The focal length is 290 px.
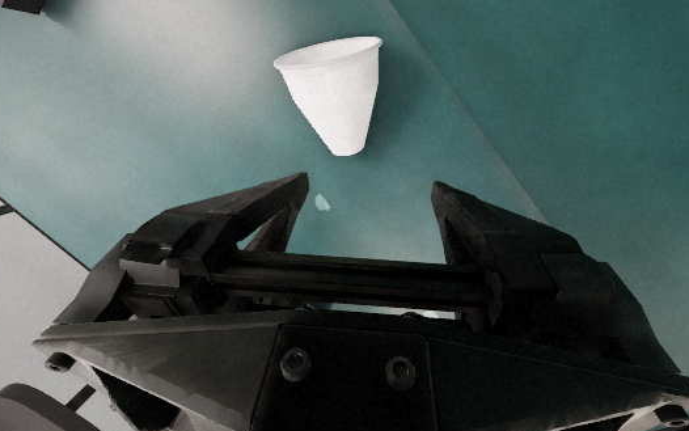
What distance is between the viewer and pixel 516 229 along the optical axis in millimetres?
84

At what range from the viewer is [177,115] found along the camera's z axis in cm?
29.0

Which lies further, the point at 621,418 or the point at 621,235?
the point at 621,235

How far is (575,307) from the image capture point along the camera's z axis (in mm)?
67

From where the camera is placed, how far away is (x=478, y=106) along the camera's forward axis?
240 millimetres

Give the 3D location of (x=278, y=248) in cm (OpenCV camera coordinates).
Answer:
(-3.0, 1.5, 13.3)

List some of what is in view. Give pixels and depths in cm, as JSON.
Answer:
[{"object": "white cup", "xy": [345, 100], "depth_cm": 19.8}]

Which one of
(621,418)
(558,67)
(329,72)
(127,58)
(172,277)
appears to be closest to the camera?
(621,418)

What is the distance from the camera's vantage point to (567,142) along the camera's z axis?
9.41 inches

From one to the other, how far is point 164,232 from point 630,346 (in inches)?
4.87

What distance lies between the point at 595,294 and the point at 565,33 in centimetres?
24.1

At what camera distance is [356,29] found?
0.764 ft

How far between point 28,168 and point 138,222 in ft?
0.438

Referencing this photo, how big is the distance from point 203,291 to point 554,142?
286 mm

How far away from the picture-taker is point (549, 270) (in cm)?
7.0

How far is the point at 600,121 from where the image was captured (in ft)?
0.750

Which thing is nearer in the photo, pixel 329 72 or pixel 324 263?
pixel 324 263

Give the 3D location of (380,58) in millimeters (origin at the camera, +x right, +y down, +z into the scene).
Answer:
(31, -133, 238)
